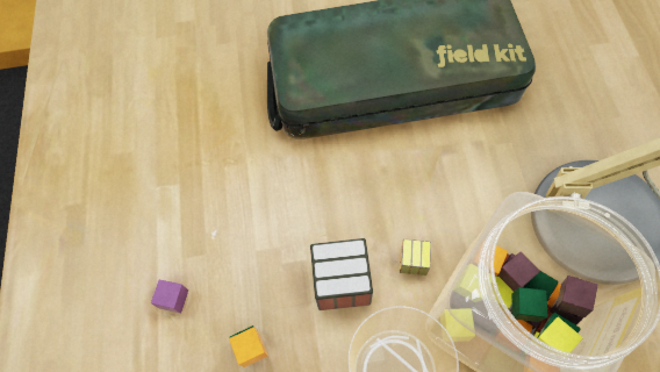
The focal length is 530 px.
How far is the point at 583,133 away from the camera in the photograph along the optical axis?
619 mm

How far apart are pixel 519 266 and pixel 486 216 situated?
9.1 centimetres

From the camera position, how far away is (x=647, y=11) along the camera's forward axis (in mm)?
690

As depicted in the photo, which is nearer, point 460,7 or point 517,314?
point 517,314

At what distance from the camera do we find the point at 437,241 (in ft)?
1.87

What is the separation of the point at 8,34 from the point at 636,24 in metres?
1.62

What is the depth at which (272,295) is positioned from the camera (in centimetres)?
55.2

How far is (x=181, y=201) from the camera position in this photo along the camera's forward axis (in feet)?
1.97

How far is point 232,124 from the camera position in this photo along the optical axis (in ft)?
2.11

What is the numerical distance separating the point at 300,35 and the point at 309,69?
1.95 inches

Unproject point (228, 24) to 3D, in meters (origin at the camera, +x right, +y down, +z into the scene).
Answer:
(-0.138, -0.218, 0.709)

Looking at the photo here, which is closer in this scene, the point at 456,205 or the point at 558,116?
the point at 456,205

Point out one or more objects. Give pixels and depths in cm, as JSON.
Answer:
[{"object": "dark green case", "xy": [344, 44], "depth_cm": 60.0}, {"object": "small orange cube", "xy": [249, 348], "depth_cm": 48.0}, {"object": "puzzle cube", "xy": [338, 259], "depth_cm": 50.8}, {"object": "green block", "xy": [529, 305], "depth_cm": 48.5}, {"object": "plum block", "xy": [579, 293], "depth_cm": 46.2}]

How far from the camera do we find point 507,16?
1.994 ft

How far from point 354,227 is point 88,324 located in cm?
30.0

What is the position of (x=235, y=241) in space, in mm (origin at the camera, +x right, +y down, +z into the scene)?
(-105, 61, 579)

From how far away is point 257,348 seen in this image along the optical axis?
48.0 cm

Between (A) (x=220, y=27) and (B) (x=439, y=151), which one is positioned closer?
(B) (x=439, y=151)
